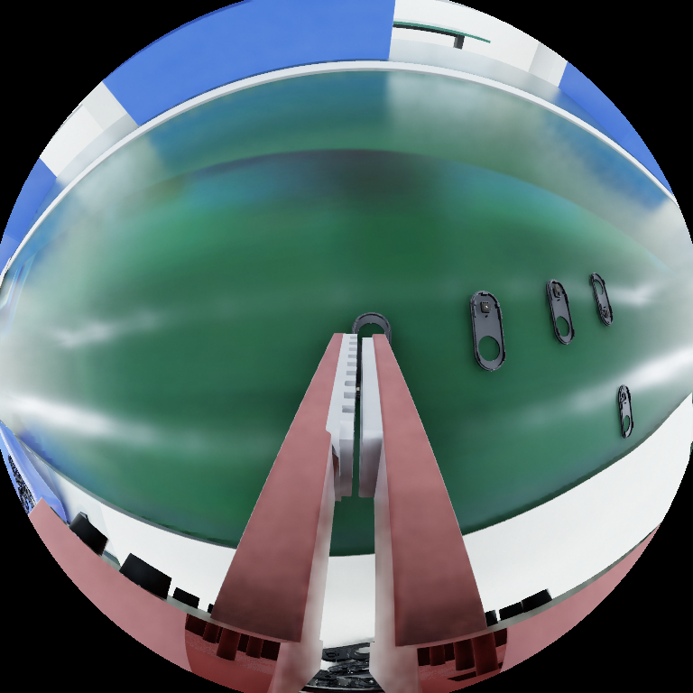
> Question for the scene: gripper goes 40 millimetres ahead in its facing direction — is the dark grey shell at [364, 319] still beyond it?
no
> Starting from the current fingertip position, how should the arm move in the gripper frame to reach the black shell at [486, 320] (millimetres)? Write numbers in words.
right by fifty-one millimetres; up by ten millimetres; forward by twenty millimetres
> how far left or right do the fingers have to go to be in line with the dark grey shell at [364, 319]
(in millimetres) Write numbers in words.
right by two millimetres
